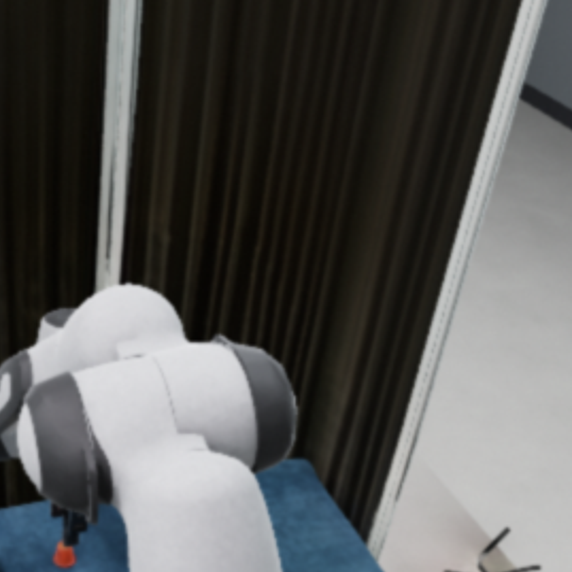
<question>From where the camera sits, does pixel 162,275 lie nearer than pixel 200,460?</question>
<answer>no</answer>
<question>In terms of depth, which comes first from the camera: pixel 186,434 or pixel 164,135?</question>
<answer>pixel 186,434</answer>
<question>Camera distance of pixel 315,149? Round it. Say it as you would aloud.</question>
<answer>one hundred forty-seven centimetres</answer>
<question>the depth at pixel 396,120? Round it. Say it as you would aloud.</question>
<answer>one hundred forty-three centimetres</answer>
<question>How far away from the viewer does pixel 43,49 sit? Round it. Say it as you would aloud.</question>
<answer>one hundred thirty-six centimetres</answer>
<question>If I drew a straight line from pixel 186,434 to pixel 396,120, how long would it be? Round it. Say it as you would aloud.</question>
<answer>seventy-nine centimetres</answer>
